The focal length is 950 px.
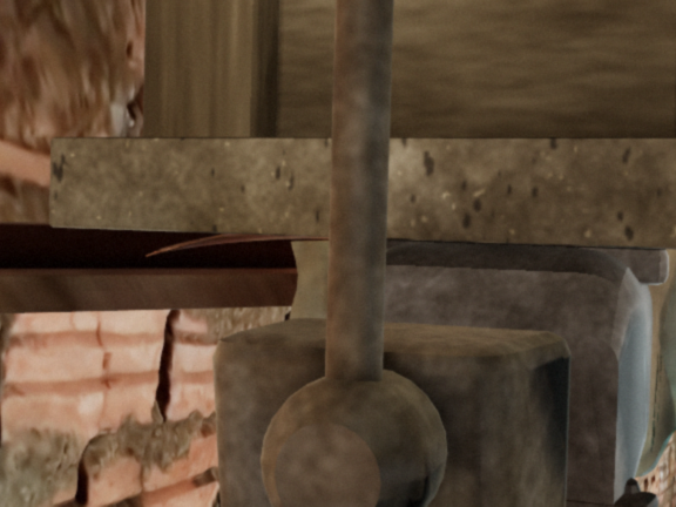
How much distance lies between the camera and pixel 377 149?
0.519ft

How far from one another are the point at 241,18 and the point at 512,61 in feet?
0.317

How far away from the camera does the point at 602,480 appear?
0.870ft

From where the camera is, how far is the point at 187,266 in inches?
19.70

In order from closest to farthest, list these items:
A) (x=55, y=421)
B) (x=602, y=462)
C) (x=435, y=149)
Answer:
(x=602, y=462), (x=435, y=149), (x=55, y=421)

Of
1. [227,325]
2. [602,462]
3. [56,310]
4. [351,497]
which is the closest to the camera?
[351,497]

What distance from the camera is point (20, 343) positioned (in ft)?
2.425

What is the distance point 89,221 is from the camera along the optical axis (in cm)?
33.4

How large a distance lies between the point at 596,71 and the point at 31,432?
0.585 meters

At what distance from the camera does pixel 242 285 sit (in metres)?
0.485

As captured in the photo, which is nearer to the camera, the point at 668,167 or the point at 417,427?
the point at 417,427

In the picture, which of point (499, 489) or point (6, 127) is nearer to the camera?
point (499, 489)

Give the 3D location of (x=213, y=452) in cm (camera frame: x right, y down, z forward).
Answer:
(-12.6, 20.2, 96.6)

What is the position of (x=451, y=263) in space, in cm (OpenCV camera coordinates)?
(3.5, 0.3, 29.4)

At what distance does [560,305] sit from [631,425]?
1.70 inches

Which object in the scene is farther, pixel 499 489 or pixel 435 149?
pixel 435 149

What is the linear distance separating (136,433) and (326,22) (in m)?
0.606

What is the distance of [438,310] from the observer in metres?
0.283

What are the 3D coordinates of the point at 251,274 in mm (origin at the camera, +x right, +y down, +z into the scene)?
(-44, 11, 487)

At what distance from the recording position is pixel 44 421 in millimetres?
763

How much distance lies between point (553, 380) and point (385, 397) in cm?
5.7

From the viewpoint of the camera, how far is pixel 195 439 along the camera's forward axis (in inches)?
36.86

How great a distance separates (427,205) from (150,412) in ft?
2.104
